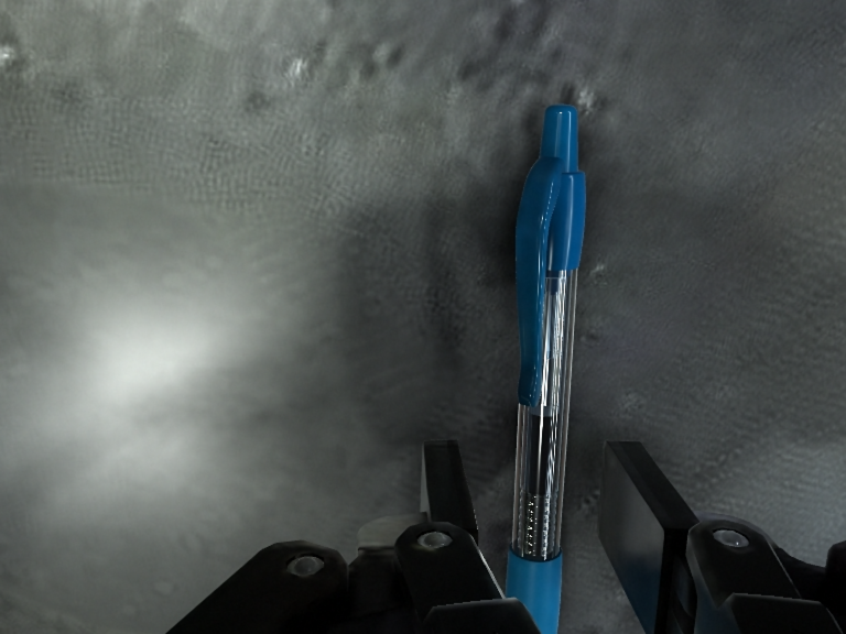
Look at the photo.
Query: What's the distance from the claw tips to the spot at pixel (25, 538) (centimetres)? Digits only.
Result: 10.4
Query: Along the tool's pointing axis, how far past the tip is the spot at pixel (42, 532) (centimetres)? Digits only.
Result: 0.5
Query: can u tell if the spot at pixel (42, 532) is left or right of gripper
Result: left
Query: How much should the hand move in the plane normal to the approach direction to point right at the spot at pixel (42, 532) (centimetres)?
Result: 9.9 left, then 1.1 down
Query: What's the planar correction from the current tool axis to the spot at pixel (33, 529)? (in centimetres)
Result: 10.1 left, then 1.1 down
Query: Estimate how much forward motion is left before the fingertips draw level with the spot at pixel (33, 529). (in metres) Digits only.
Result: 0.005
